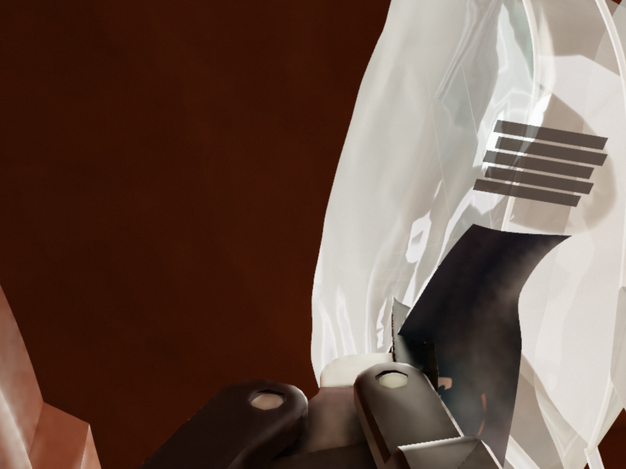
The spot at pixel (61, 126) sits 22.4 cm from the camera.
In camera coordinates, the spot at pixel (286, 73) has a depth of 20.3 cm.
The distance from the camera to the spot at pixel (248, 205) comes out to 22.8 cm.
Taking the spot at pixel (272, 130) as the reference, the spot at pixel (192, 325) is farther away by 4.6 cm.
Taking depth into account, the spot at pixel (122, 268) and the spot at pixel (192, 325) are 2.8 cm apart.
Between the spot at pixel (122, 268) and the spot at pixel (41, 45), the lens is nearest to the spot at pixel (41, 45).
